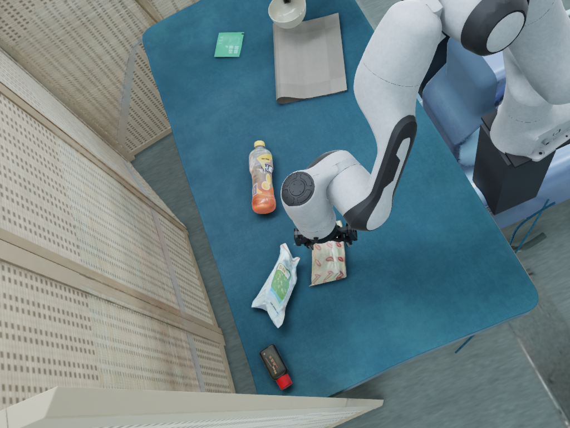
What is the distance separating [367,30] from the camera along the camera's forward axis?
5.264 ft

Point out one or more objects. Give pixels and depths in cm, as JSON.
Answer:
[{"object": "beige bowl", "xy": [291, 15], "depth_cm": 161.7}, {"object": "placemat", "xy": [317, 72], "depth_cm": 158.6}, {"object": "small black bottle", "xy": [271, 364], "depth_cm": 126.3}, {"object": "green packet", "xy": [229, 46], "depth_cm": 171.9}, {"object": "clear bottle", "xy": [261, 164], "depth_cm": 144.7}]

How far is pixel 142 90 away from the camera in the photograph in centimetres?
225.2

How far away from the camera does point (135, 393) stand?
399 mm

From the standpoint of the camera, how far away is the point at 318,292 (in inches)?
52.44

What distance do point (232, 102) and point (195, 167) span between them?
0.804 feet

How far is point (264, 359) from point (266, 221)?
0.38 metres

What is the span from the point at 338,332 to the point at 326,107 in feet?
2.17

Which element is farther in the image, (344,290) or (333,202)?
(344,290)

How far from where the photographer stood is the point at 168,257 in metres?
1.96

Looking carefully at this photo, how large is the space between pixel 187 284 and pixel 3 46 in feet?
3.50

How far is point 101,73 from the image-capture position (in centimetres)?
207.7

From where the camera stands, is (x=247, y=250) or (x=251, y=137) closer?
(x=247, y=250)

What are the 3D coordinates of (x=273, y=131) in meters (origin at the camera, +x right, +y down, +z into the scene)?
(-0.034, -0.249, 1.556)

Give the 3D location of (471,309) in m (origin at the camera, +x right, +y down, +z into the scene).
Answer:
(0.440, 0.226, 1.220)

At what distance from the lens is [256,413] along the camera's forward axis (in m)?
0.68

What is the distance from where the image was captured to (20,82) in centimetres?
162.0

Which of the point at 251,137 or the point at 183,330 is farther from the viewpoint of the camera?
the point at 183,330
